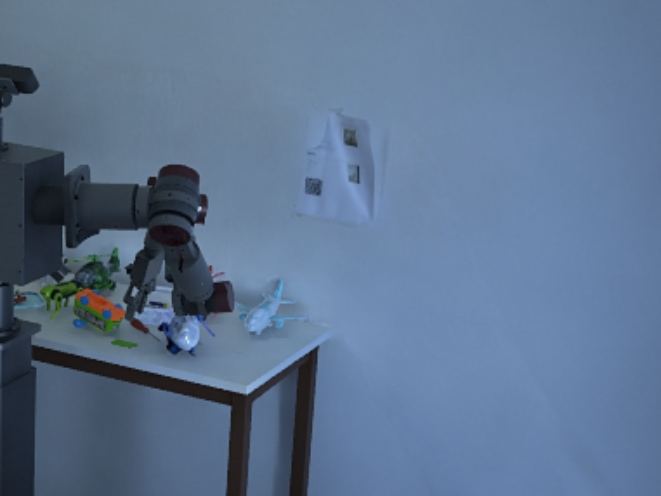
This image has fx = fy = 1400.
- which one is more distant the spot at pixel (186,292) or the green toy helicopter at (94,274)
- The green toy helicopter at (94,274).
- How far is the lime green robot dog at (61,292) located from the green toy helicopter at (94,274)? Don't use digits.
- Seventeen centimetres.
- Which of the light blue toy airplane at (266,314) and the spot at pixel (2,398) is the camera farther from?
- The light blue toy airplane at (266,314).
